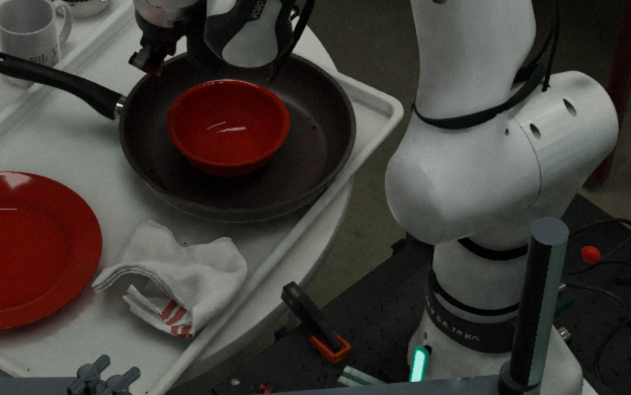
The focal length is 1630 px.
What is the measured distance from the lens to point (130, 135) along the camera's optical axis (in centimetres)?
215.7

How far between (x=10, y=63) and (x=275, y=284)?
18.56 inches

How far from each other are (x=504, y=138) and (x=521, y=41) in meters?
0.092

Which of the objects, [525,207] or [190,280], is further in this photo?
[190,280]

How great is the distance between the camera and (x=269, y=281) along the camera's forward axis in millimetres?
2042

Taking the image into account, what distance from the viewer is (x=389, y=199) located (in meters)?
1.530

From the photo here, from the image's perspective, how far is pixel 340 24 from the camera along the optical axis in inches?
135.43

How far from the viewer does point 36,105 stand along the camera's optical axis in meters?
2.226

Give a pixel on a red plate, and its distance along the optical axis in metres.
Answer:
(36, 248), 2.057 metres

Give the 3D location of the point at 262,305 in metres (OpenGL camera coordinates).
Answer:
(-0.065, -0.133, -2.016)

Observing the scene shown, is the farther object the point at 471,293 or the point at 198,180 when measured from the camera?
the point at 198,180

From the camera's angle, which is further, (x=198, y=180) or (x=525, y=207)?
(x=198, y=180)

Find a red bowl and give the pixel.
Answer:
(226, 115)

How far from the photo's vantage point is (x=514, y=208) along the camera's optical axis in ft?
5.042

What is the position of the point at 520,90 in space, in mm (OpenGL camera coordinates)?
(192, 100, -1515)

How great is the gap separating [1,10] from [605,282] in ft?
2.950

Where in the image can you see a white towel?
(176, 296)

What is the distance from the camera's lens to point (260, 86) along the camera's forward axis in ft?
7.159

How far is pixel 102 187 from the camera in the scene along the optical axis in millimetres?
2135

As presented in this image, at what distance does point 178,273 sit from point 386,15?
1594 mm
